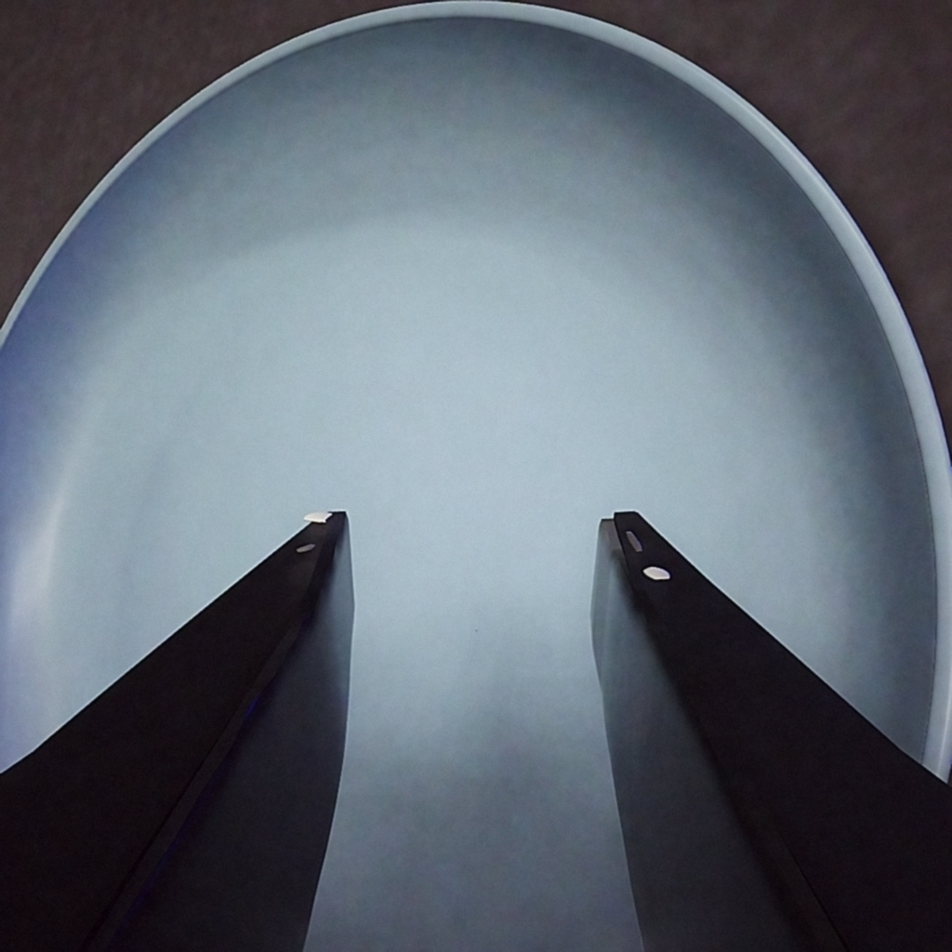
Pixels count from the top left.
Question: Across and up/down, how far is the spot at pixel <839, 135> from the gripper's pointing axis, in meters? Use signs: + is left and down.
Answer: (-0.057, -0.017)

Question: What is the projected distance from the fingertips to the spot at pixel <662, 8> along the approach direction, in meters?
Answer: 0.122

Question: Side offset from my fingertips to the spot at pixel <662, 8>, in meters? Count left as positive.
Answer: -0.033

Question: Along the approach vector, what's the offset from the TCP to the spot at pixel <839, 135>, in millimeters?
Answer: 89

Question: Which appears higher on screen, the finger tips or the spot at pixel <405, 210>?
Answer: the spot at pixel <405, 210>

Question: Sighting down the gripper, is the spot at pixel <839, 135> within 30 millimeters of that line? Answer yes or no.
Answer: no

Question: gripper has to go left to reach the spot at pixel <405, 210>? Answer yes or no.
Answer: yes

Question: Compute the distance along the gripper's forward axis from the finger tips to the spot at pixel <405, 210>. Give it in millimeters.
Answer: 120

